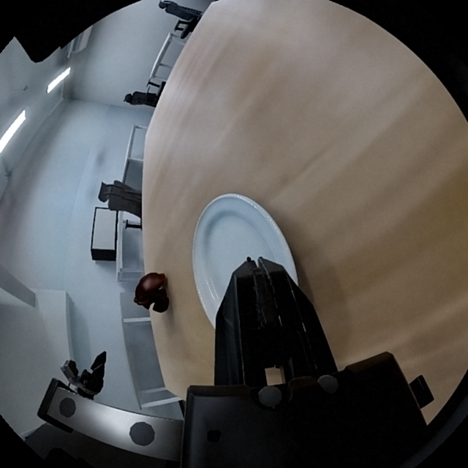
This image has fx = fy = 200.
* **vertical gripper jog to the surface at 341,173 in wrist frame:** 4.3 cm up.
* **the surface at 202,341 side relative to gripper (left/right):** Left.
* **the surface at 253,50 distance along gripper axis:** 20.9 cm.
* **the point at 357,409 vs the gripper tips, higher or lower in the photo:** Lower.
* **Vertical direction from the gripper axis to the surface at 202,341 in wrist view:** Down.
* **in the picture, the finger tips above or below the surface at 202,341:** Above.
